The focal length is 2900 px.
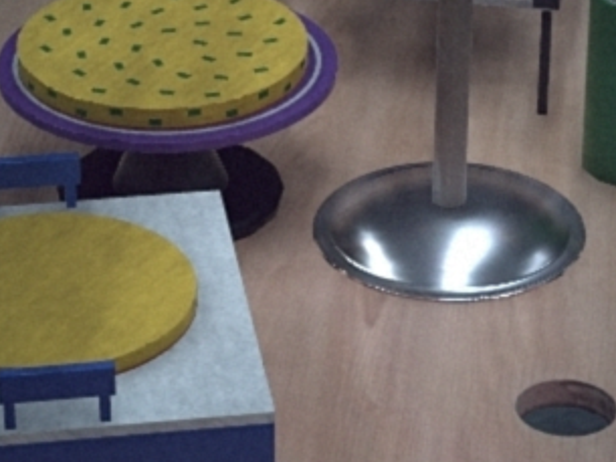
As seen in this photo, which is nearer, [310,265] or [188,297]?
[188,297]

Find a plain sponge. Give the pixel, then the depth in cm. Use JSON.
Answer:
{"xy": [63, 311], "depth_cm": 133.9}

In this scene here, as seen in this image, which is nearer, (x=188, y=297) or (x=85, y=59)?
(x=188, y=297)

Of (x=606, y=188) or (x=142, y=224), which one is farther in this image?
(x=606, y=188)

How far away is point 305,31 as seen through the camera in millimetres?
1564

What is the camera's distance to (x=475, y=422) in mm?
1414

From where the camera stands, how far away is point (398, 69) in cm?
173.7

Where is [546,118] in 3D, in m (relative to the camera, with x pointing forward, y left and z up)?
(1.684, -0.138, 0.066)

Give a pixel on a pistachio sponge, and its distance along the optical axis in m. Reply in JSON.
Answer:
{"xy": [162, 65], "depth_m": 1.529}

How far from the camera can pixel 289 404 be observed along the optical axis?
1428 mm

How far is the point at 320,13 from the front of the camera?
1802 millimetres

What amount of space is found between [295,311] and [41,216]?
160 mm

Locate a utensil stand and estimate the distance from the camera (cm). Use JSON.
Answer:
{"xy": [465, 255], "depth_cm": 152.5}

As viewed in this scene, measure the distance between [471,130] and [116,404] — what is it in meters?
0.44

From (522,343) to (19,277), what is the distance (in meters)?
0.27

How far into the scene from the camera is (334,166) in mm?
1634

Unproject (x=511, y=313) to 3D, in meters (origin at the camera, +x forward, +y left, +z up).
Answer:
(1.500, -0.106, -0.043)

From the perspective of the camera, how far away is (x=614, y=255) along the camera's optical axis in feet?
5.09

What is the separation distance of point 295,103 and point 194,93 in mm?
56

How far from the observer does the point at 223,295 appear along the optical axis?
1.37m
